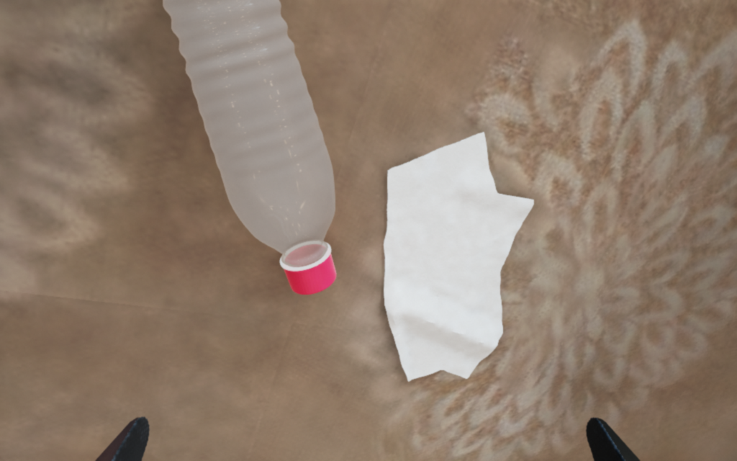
quick check: the white paper sheet near (453, 217) left or right of the tool tip right
With respect to the TCP, which is closer, the surface at (396, 300) or the translucent plastic bottle near (282, 210)? the translucent plastic bottle near (282, 210)
Is the arm lined up on the surface at (405, 196), give or take 3 centimeters? Write 1 for yes and 0 for no. 0
By how much should the gripper move forward to bring its tips level with the white paper sheet near (453, 217)? [centimeters] 20.8 centimeters
How much farther forward along the tool axis is the surface at (405, 196) than the fingertips? [centimeters] 20.0 centimeters
Which way must you shift to be aligned with the surface at (80, 367): left or right? left
